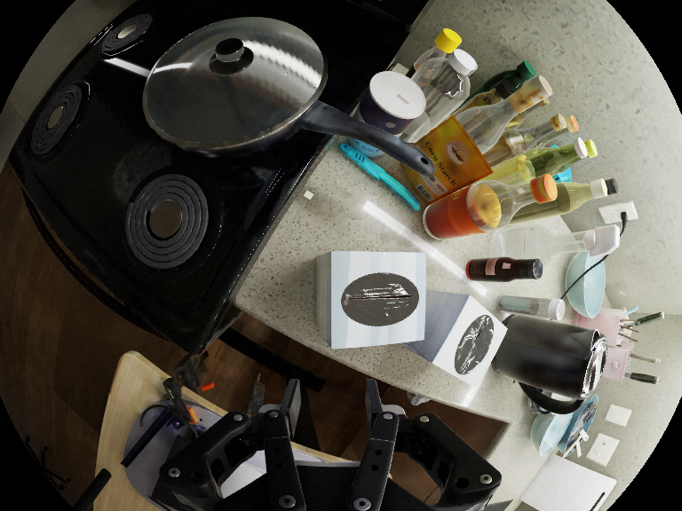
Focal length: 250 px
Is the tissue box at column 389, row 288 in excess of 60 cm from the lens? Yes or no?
no

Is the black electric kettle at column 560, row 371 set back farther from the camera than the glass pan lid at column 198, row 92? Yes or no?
yes

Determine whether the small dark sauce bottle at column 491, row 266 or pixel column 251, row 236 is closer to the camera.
Between the small dark sauce bottle at column 491, row 266 and pixel column 251, row 236, the lens is nearest to pixel column 251, row 236.

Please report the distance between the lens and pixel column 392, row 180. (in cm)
The estimated depth of pixel column 392, row 180 from the camera is 42.4 cm.

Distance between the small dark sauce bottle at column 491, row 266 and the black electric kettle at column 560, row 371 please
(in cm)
The actual distance between the small dark sauce bottle at column 491, row 266 and the black electric kettle at column 560, row 371 is close to 23.8 cm.

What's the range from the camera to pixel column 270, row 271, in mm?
From where the picture was taken, pixel column 270, row 271 is about 384 mm away.

